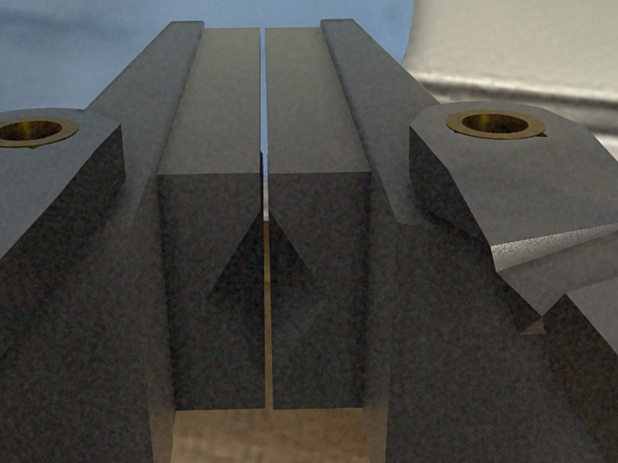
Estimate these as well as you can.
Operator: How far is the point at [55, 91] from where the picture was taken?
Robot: approximately 172 mm
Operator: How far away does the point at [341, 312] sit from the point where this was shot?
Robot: approximately 64 mm
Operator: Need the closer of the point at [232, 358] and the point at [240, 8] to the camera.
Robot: the point at [232, 358]
